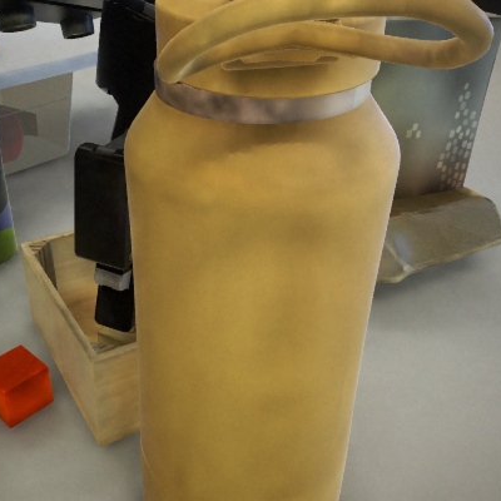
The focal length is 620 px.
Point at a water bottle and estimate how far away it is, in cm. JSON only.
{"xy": [283, 234], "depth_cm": 17.6}
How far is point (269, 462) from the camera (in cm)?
22.8
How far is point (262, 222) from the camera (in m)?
0.174
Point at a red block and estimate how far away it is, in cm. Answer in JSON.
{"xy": [14, 378], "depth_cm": 34.3}
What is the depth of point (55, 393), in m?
0.374
